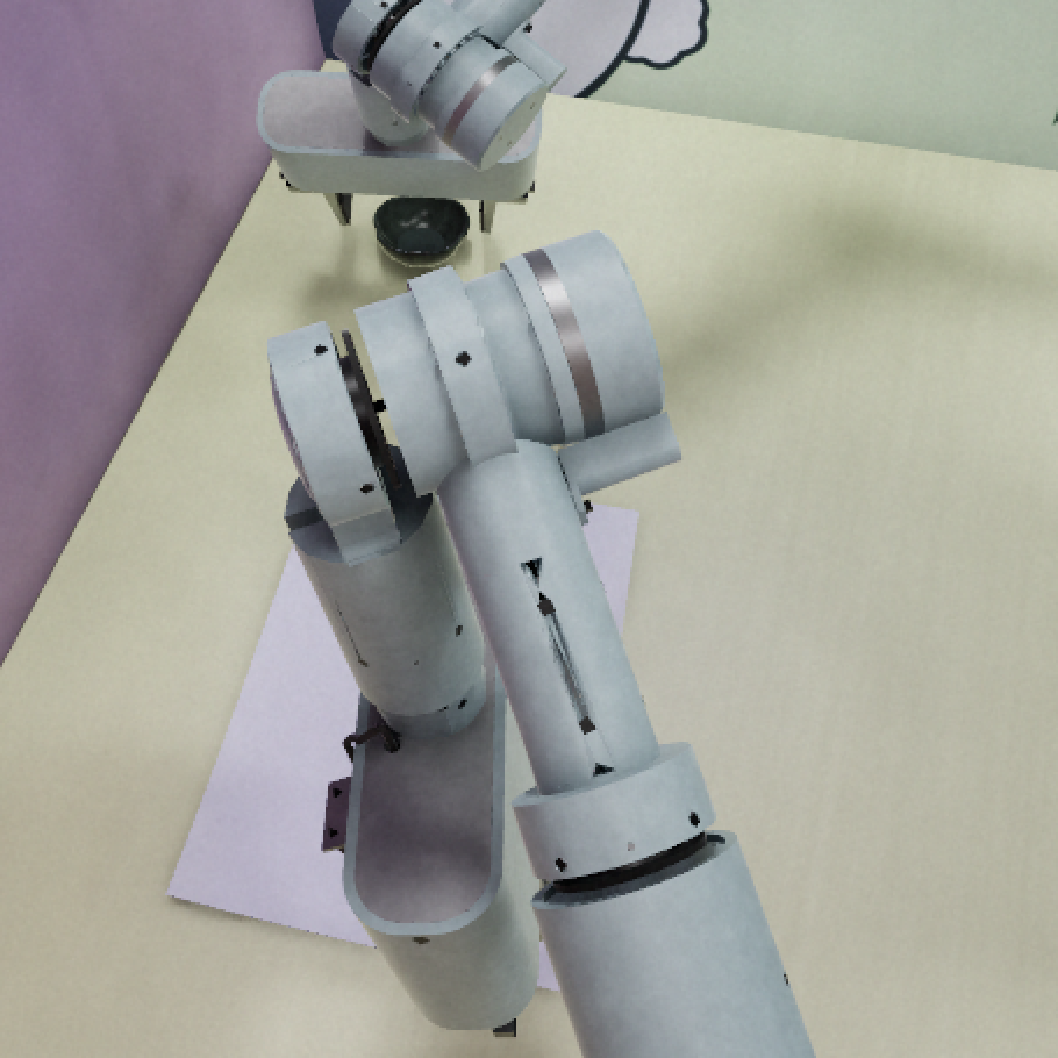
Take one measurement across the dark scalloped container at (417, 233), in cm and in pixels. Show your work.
Physical span ~ 6.3 cm
Edges: (374, 229), (467, 234)
Span in pixels = sqrt((467 - 374)**2 + (234 - 229)**2) = 93 px
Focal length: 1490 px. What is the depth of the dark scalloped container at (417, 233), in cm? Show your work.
Depth = focal length * physical span / span in pixels = 1490 * 6.3 / 93 = 100.9 cm
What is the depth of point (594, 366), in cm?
36.0
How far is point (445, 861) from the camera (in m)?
0.438
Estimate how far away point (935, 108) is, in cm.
106.8
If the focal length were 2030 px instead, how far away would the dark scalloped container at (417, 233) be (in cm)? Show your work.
Depth = focal length * physical span / span in pixels = 2030 * 6.3 / 93 = 137.5 cm
